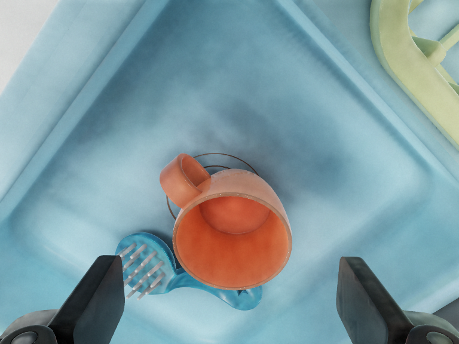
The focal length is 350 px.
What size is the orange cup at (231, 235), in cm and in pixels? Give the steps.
Real size ≈ 6.2 cm
Opposite edges: (218, 172), (242, 289)
Size in pixels = sqrt((242 - 218)^2 + (289 - 172)^2) = 119 px
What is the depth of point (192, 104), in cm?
17.9
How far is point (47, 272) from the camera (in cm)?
21.2
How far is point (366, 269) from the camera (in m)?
0.108
